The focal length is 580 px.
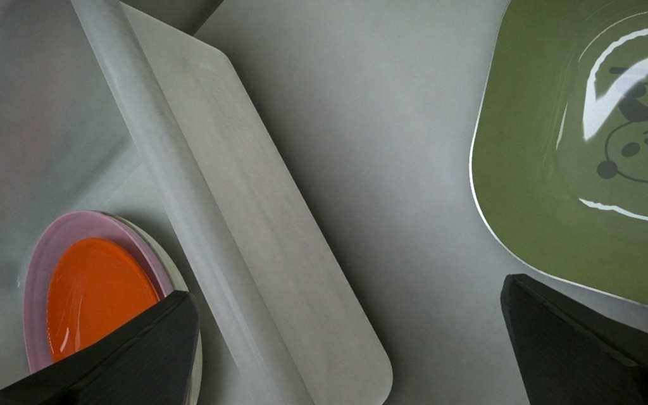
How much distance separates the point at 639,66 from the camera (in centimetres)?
25.1

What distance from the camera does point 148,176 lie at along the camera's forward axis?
437 mm

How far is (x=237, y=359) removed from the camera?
0.724 feet

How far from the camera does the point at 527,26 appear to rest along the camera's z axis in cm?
25.5

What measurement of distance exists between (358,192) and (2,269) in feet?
1.243

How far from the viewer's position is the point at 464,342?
306 mm

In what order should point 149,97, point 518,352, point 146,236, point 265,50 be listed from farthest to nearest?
point 146,236
point 265,50
point 149,97
point 518,352

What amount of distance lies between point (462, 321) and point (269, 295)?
108 mm

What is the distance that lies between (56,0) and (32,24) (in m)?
0.020

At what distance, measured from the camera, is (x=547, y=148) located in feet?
0.893

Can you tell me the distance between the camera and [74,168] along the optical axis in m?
0.447

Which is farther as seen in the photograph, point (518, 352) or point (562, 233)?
point (562, 233)

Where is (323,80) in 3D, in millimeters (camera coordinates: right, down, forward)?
(-1, -73, 348)

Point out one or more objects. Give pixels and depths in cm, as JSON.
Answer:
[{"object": "beige round plate", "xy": [175, 273], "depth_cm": 39.2}]

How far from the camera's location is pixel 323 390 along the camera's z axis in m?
0.256

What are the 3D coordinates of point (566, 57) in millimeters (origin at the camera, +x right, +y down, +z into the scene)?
(110, -66, 265)

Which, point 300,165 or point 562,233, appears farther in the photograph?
point 300,165
